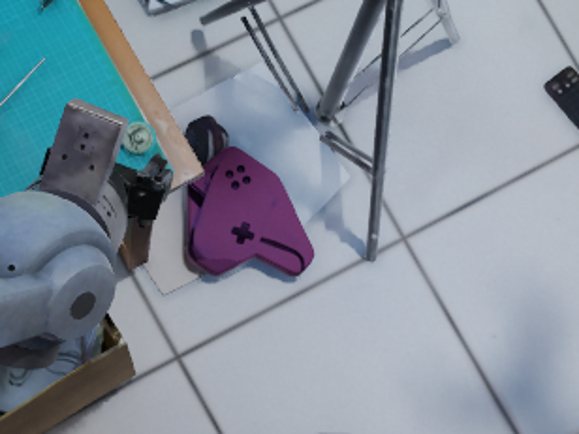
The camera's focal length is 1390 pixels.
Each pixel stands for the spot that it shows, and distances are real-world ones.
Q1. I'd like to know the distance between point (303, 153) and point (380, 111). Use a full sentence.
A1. The distance from point (303, 153) to point (380, 111) is 0.9ft.

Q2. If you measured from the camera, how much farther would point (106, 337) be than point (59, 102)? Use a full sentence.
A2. Subtracting the depth of point (59, 102) from that of point (106, 337) gives 0.7ft.

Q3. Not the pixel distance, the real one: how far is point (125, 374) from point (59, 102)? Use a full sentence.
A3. From point (125, 374) to point (59, 102) it is 1.3ft.

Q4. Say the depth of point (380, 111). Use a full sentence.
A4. Point (380, 111) has a depth from the camera of 4.5ft.

